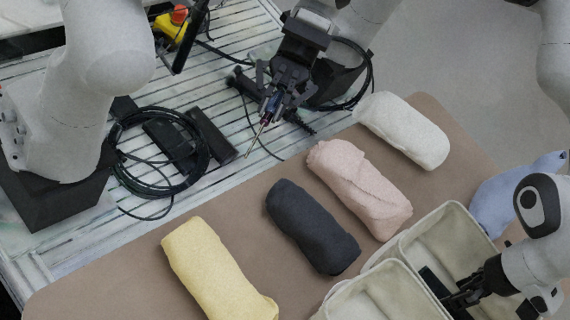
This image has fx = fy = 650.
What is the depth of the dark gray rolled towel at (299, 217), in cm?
121.7
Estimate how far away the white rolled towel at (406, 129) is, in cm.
150.8
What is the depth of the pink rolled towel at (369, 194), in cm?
132.8
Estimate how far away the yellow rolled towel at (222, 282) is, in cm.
109.2
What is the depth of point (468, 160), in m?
1.611
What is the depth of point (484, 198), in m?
1.473
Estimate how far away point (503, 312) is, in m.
1.281
